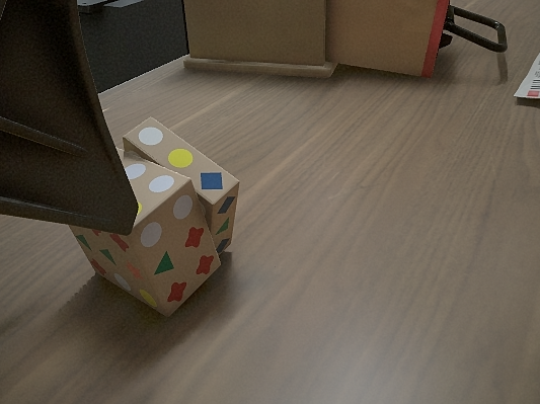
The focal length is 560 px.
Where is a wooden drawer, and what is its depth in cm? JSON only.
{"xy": [386, 43], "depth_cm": 51.2}
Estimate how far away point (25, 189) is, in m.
0.170
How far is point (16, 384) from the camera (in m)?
0.225
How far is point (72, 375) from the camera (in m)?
0.229
